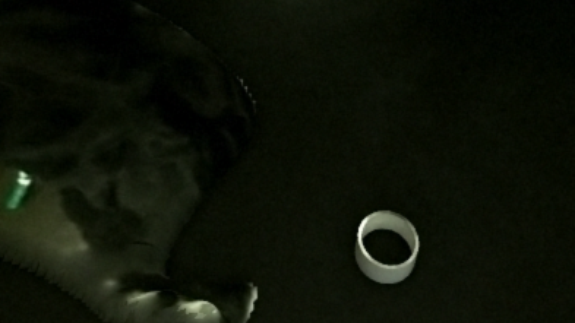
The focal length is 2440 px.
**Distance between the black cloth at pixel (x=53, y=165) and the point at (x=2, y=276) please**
17cm

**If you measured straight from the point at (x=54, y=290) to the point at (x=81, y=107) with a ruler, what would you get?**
27cm

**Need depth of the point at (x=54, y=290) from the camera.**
339cm

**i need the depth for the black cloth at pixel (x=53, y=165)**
344cm

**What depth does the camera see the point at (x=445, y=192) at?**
349cm

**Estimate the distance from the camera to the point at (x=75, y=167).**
344cm

